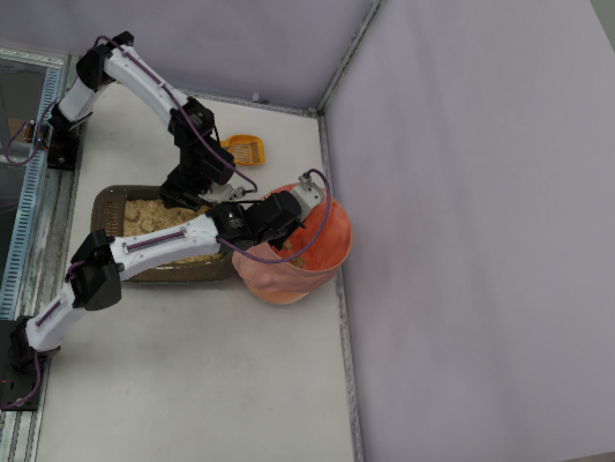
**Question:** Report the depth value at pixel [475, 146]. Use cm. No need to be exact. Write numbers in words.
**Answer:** one hundred seven centimetres

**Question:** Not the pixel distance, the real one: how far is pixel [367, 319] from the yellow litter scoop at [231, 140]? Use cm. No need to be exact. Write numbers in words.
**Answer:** sixty-seven centimetres

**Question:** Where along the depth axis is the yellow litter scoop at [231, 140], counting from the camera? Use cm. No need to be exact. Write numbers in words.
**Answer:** one hundred sixty-four centimetres

